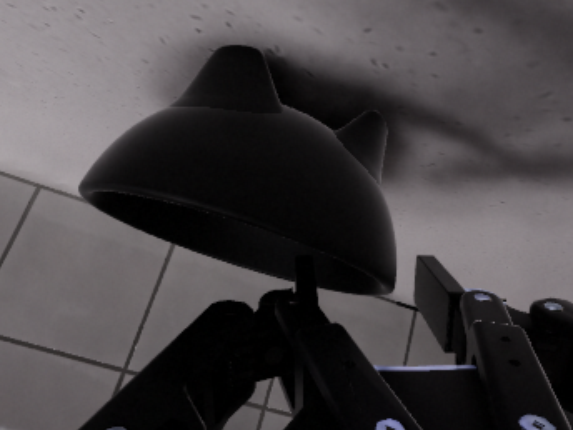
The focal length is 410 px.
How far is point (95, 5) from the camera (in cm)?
14.3
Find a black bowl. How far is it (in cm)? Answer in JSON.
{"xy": [247, 205], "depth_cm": 10.5}
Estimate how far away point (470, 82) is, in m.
0.125
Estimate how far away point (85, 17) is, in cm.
15.2
